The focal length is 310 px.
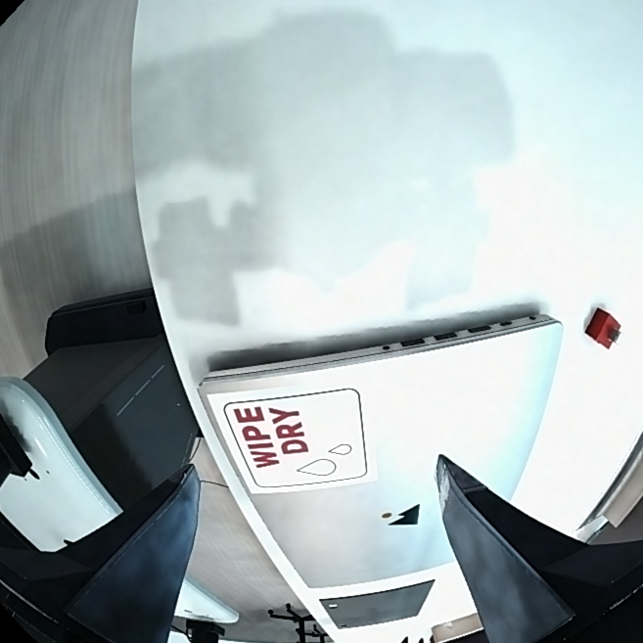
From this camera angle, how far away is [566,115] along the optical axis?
0.121m

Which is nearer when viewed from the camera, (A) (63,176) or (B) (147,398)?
(B) (147,398)

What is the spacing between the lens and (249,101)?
4.81 inches

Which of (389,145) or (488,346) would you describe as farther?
(488,346)

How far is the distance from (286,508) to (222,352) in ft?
0.418

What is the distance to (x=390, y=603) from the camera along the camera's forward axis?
37.5 centimetres

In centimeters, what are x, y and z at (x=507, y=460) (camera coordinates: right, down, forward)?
(14.7, 11.3, 19.7)

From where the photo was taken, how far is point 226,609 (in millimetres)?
416

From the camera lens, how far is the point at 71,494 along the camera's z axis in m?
0.228

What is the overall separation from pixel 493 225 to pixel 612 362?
21.0 cm

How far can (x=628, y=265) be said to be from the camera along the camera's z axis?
16.2 cm

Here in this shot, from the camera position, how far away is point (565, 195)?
0.143m

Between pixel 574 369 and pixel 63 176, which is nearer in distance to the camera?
pixel 574 369

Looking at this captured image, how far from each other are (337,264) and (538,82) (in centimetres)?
17.8

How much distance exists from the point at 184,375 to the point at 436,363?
0.149 m

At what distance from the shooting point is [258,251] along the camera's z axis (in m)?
0.152

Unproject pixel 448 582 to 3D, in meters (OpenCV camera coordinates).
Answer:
(0.212, 0.460, 0.366)
